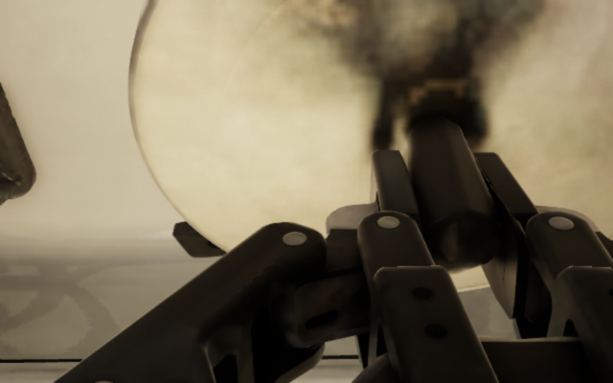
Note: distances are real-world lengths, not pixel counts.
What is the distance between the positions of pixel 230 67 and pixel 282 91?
0.013m

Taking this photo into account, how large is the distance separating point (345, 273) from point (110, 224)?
1.055 feet

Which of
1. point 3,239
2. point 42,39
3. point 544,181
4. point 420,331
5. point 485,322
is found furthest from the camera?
point 3,239

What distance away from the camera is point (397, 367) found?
0.284ft

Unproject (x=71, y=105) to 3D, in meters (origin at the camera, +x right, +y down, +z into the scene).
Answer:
(-0.125, -0.046, 0.348)

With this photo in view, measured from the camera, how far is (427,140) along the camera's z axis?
0.516 feet

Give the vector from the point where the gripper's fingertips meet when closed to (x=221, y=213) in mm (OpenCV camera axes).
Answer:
(-58, 7, 18)

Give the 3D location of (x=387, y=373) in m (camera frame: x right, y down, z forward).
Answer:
(0.011, 0.026, 0.092)

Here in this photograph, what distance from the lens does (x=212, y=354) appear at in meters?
0.098

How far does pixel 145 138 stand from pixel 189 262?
25.6 cm

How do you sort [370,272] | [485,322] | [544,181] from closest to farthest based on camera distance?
[370,272] → [544,181] → [485,322]

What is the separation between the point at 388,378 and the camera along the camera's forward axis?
9.1cm

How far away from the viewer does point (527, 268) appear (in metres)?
0.129

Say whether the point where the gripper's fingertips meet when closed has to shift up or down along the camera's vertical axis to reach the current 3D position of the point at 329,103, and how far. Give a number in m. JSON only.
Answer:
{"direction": "up", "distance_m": 0.020}

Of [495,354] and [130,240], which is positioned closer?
[495,354]

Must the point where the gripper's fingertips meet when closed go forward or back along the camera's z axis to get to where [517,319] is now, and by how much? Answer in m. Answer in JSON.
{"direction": "back", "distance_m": 0.037}

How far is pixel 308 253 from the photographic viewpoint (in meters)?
0.116

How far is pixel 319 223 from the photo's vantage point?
0.191m

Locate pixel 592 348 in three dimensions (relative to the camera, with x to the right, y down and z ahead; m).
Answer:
(0.039, 0.022, 0.091)

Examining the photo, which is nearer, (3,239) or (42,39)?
(42,39)

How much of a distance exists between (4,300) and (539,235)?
0.360 metres

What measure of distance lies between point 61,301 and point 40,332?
0.073 feet

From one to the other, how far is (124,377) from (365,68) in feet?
0.296

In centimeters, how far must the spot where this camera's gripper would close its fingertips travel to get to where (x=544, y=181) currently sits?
3.2

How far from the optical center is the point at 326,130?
164mm

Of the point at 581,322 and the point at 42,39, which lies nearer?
the point at 581,322

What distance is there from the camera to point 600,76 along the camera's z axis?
151 millimetres
